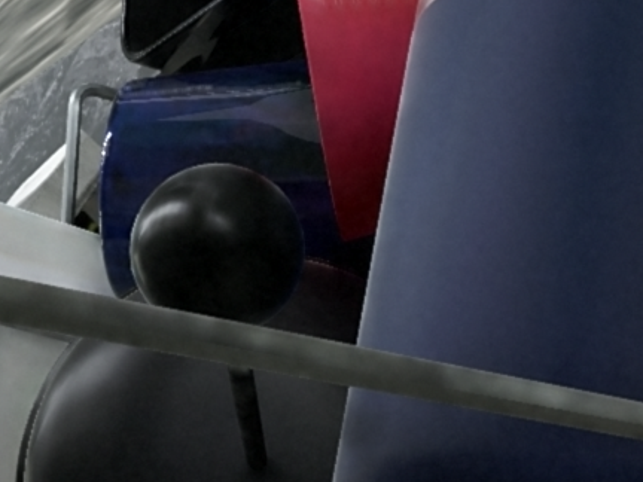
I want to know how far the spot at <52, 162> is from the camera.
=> 686 mm
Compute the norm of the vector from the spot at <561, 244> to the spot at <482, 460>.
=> 33 mm
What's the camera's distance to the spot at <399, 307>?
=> 258 mm
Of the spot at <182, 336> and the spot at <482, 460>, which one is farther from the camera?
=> The spot at <482, 460>
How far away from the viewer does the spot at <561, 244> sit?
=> 242 mm
